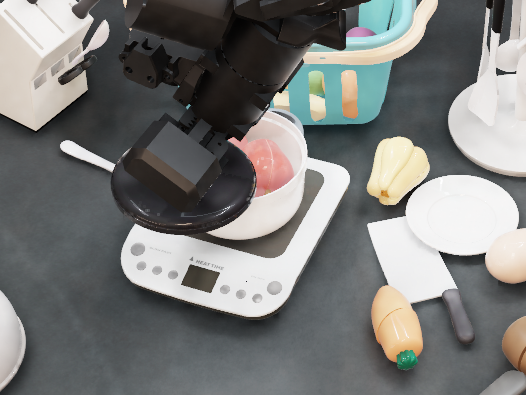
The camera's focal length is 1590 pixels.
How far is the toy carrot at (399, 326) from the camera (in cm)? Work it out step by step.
True size ≈ 3.6 cm
Edges: (375, 333), (418, 322)
Size in the image = √((418 − 375)² + (333 − 322)²) = 44 px
Distance from the camera = focal length × true size / size in the image = 1590 × 3.6 / 44 = 130.1 cm
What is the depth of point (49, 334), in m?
1.314
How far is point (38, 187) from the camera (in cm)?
144.5
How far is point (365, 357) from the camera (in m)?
1.292
